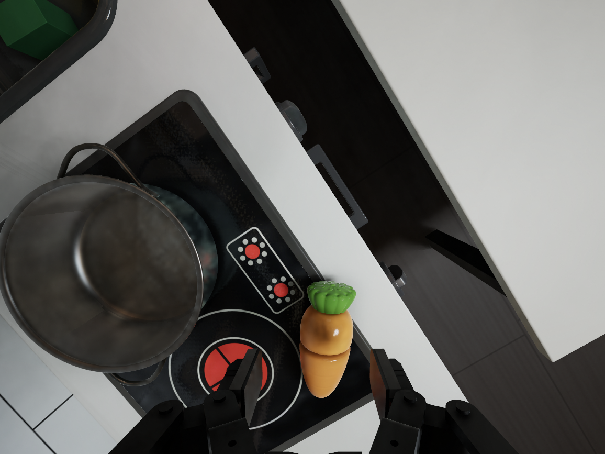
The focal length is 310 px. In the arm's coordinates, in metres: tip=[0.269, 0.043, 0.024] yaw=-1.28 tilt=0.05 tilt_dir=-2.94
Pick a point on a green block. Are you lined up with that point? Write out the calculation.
Green block: pixel (34, 34)
Where the gripper would land: (316, 332)
Error right in the image ≈ -0.211 m
Error up in the image ≈ 0.206 m
Image right, in the arm's axes = (cos(yaw), sin(yaw)) = (cos(-1.28), sin(-1.28)) = (0.287, -0.958)
Image up, in the arm's axes = (-sin(yaw), cos(yaw)) = (0.958, 0.287)
Move = error right × image right + error up × image up = -0.211 × (0.287, -0.958) + 0.206 × (0.958, 0.287) = (0.137, 0.261) m
New position = tip + move = (0.269, 0.043) + (0.137, 0.261) = (0.406, 0.304) m
Length of the move = √(0.137² + 0.261²) = 0.295 m
Lined up (within 0.02 m)? 0.295 ≥ 0.02, so no
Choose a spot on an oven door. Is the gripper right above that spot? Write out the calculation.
Oven door: pixel (315, 151)
Where the gripper would land: (316, 332)
Error right in the image ≈ -0.003 m
Error up in the image ≈ 0.129 m
Image right, in the arm's axes = (cos(yaw), sin(yaw)) = (cos(-1.28), sin(-1.28)) = (0.287, -0.958)
Image up, in the arm's axes = (-sin(yaw), cos(yaw)) = (0.958, 0.287)
Move = error right × image right + error up × image up = -0.003 × (0.287, -0.958) + 0.129 × (0.958, 0.287) = (0.123, 0.040) m
New position = tip + move = (0.269, 0.043) + (0.123, 0.040) = (0.392, 0.083) m
Length of the move = √(0.123² + 0.040²) = 0.129 m
Lined up (within 0.02 m)? 0.129 ≥ 0.02, so no
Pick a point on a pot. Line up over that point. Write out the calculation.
Pot: pixel (82, 295)
Where the gripper would land: (316, 332)
Error right in the image ≈ -0.173 m
Error up in the image ≈ 0.015 m
Image right, in the arm's axes = (cos(yaw), sin(yaw)) = (cos(-1.28), sin(-1.28)) = (0.287, -0.958)
Image up, in the arm's axes = (-sin(yaw), cos(yaw)) = (0.958, 0.287)
Move = error right × image right + error up × image up = -0.173 × (0.287, -0.958) + 0.015 × (0.958, 0.287) = (-0.035, 0.170) m
New position = tip + move = (0.269, 0.043) + (-0.035, 0.170) = (0.234, 0.213) m
Length of the move = √((-0.035)² + 0.170²) = 0.174 m
Already lined up (within 0.02 m)? 0.174 ≥ 0.02, so no
